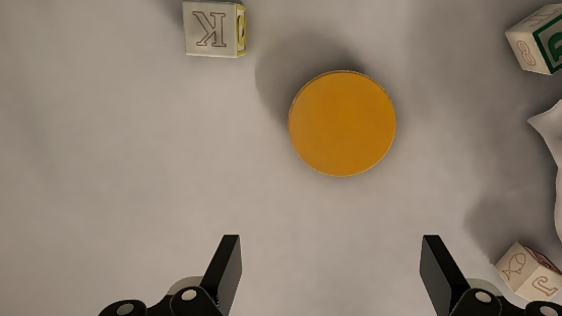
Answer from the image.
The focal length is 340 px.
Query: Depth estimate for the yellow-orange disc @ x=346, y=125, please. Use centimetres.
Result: 23 cm
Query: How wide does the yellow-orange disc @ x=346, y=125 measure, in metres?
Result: 0.07 m
